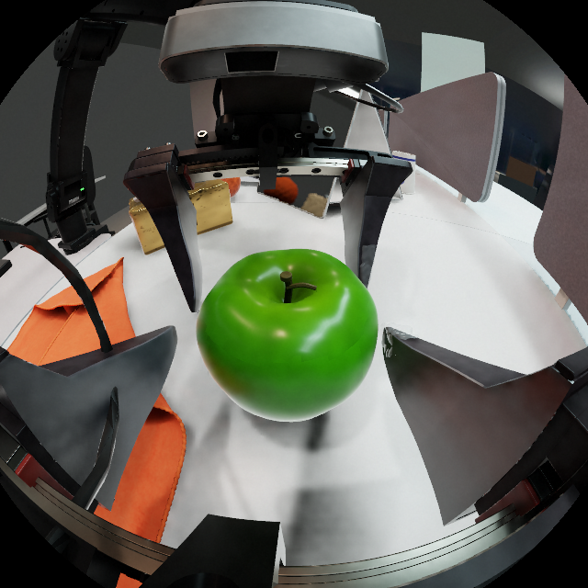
Which is closer to where the photo was taken from, the point at (383, 194) or the green apple at (259, 352)? the green apple at (259, 352)
Depth reading at the point at (414, 348) (centimetres)? 7 centimetres
Looking at this photo, is the point at (353, 458) or the point at (386, 311) farther from where the picture was taken? the point at (386, 311)
Is the point at (480, 344) more remote from the camera than the point at (388, 247)? no
please estimate depth for the point at (314, 380)
Report lengths in centimetres. 7 centimetres
how far between the point at (388, 247) and the green apple at (259, 352)
Report lengths in centimetres. 24 centimetres
